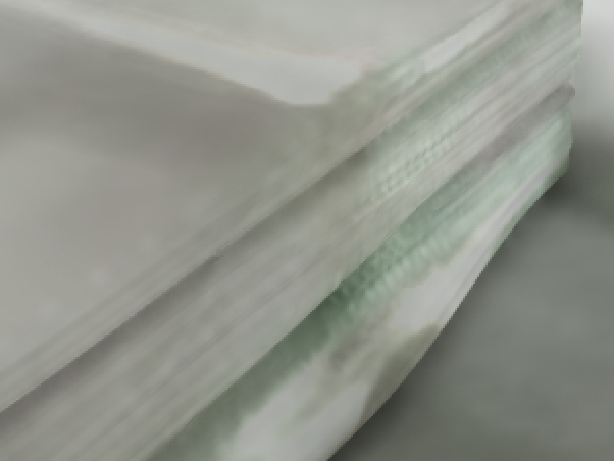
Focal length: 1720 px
Which of the spot at pixel (349, 347) and the spot at pixel (43, 172) is at the greater distance from the camera?

spot at pixel (349, 347)

I want to know how far the spot at pixel (404, 241) is from the camera. (in inches) Just the number.

11.3

Where along the depth axis is the spot at pixel (90, 74), counting from the camera, in inches? Just the number.

10.2

How far from the camera would you say the spot at pixel (500, 411) is, in inches? Just the number.

10.8

depth from camera for the spot at pixel (568, 158)
(in inches) Just the number.

13.9

What's the length of the vector from the spot at pixel (500, 411) to the spot at pixel (90, 74), in inches? Just the number.

3.3

What is the distance between the camera and the spot at pixel (510, 143), in inches? Just the number.

12.7

